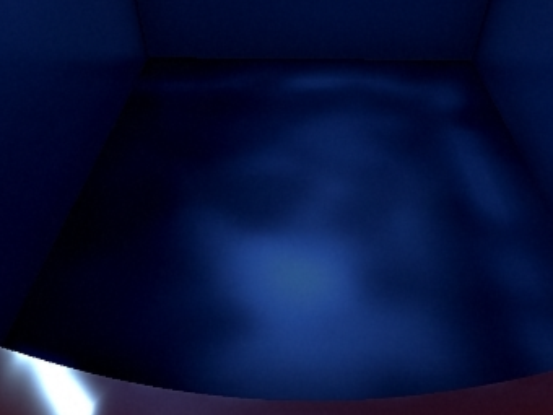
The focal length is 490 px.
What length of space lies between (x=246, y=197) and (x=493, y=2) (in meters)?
0.034

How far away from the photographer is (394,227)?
3.6 centimetres

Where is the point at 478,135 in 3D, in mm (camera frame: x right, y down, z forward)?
(18, -6, 45)

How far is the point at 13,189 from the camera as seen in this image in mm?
30

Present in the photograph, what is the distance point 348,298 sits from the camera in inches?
1.20

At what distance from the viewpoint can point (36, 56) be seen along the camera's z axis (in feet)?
0.112

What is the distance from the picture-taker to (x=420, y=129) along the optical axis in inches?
1.82

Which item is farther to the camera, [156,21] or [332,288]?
[156,21]

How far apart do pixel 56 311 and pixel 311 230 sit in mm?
18

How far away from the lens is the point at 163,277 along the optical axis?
3.2 cm

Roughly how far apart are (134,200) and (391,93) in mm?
29

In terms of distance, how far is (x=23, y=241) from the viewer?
1.23 inches

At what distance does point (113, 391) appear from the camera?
0.055 feet

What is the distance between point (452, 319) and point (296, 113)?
0.027 meters

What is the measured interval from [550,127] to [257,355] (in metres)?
0.029

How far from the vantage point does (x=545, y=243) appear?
3.4 centimetres

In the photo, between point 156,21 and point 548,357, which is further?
point 156,21

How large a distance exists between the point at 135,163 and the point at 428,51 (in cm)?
3.5

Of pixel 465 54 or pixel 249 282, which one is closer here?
pixel 249 282

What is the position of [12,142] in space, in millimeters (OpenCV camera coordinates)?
(-16, -4, 31)

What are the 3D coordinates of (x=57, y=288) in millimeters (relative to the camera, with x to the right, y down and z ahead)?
(-14, 5, 32)
